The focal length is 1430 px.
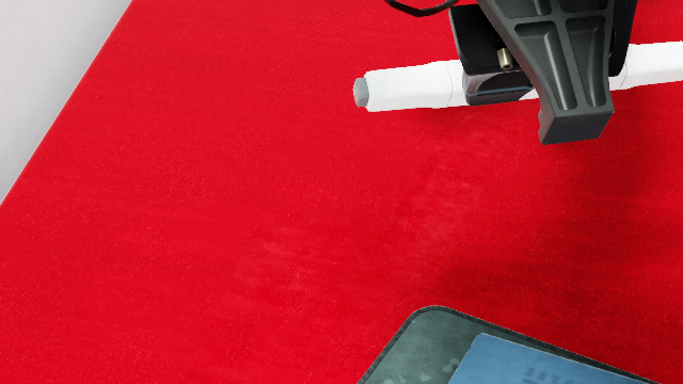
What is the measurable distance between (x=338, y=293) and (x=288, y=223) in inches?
2.50

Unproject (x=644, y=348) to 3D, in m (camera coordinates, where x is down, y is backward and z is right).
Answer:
(0.075, -0.687, 0.145)

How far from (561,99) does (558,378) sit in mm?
225

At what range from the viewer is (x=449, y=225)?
0.766 m

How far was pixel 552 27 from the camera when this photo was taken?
0.464 meters

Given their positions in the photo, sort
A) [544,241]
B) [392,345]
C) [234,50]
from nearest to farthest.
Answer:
[392,345] → [544,241] → [234,50]

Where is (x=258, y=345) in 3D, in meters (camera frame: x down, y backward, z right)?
(0.076, -0.710, -0.041)

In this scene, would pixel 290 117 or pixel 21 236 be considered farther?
pixel 290 117

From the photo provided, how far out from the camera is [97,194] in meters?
0.811

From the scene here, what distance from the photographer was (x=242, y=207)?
792 millimetres

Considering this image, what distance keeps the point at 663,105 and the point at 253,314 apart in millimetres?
277

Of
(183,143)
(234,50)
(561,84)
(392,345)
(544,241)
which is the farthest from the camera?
(234,50)

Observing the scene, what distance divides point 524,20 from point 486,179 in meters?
0.336

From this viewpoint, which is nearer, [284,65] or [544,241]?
[544,241]

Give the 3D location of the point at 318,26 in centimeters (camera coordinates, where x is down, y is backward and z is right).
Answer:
(-10.7, -92.5, -1.5)

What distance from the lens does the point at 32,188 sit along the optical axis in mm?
821

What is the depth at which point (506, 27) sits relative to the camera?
1.508 feet

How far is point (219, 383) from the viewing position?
0.693m

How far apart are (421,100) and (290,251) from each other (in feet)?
0.627

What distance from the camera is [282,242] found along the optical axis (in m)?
0.767

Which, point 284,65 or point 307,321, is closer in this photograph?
point 307,321

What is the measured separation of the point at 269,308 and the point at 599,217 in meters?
0.182

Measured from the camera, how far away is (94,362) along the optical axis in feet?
2.332
